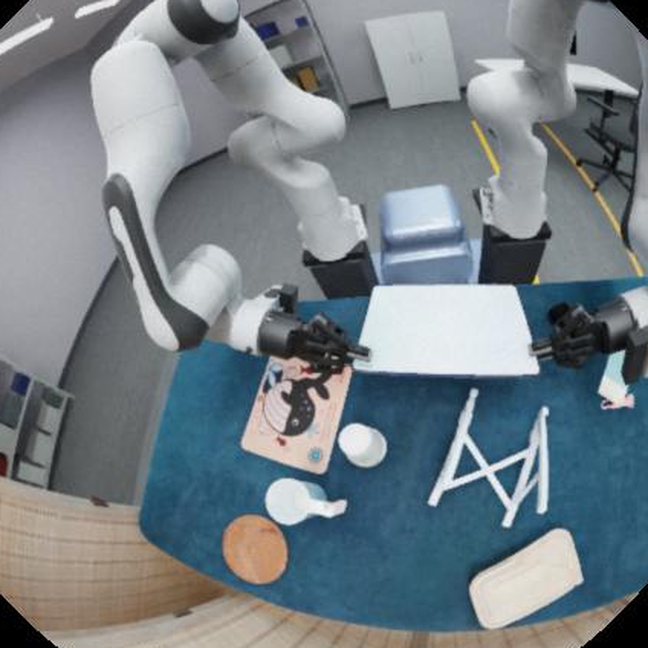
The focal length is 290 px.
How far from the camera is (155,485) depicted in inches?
23.36

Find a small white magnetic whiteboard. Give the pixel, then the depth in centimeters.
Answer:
(497, 321), 43.5 centimeters

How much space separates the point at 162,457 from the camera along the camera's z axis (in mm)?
630

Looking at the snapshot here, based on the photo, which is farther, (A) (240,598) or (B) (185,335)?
(A) (240,598)

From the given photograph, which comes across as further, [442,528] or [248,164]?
[248,164]

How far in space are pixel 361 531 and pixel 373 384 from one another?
11.16 inches

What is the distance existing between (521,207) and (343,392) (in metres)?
0.571

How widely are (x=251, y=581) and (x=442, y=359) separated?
0.555m

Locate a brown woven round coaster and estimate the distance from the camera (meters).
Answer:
[245,537], 0.467 meters

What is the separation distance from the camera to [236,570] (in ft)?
1.409

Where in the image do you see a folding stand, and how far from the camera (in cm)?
[541,506], 24.3 cm

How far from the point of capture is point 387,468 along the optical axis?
1.547ft

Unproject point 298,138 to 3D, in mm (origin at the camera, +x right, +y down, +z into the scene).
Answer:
(-46, -344, 467)

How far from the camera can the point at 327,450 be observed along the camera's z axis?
0.522 metres

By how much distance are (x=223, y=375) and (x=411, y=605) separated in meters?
0.654

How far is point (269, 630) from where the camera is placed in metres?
0.370

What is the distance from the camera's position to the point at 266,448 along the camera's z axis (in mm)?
561

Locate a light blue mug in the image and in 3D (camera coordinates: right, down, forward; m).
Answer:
(301, 503), at (-0.040, 0.338, 0.480)

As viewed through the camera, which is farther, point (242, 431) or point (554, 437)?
point (242, 431)

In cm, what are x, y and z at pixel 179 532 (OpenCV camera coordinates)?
(-33.4, 49.4, 50.9)

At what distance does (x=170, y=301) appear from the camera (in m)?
0.324
